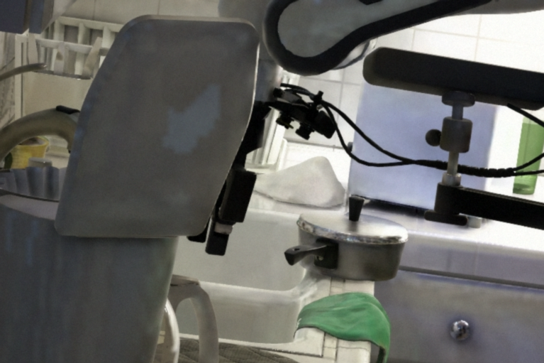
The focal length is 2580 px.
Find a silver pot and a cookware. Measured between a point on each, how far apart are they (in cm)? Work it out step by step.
Silver pot: at (352, 263), depth ≈ 355.0 cm
Cookware: at (335, 220), depth ≈ 359.2 cm
Gap across the image ≈ 6.3 cm
Depth gap = 359.2 - 355.0 = 4.2 cm
Distance = √(gap across the image² + depth gap²) = √(6.3² + 4.2²) = 7.6 cm
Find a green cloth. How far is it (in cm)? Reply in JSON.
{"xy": [358, 309], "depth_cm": 330.7}
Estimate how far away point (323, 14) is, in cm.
271.1
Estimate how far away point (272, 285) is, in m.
3.92
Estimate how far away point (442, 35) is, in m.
4.50
